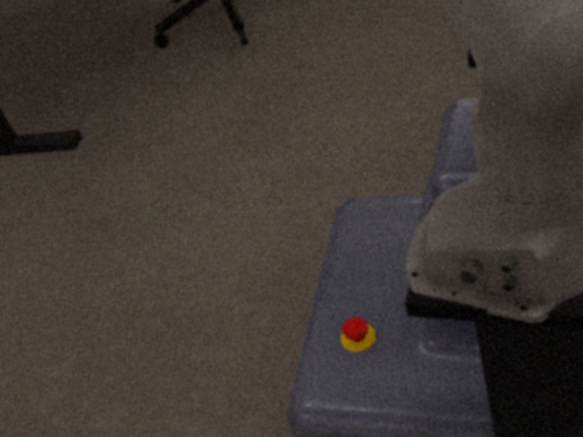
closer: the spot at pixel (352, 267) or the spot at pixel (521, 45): the spot at pixel (521, 45)
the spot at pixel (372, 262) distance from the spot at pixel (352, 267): 0.04 m
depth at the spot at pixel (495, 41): 0.66 m
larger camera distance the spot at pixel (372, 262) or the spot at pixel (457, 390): the spot at pixel (372, 262)
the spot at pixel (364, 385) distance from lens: 1.30 m
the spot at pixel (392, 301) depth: 1.41 m
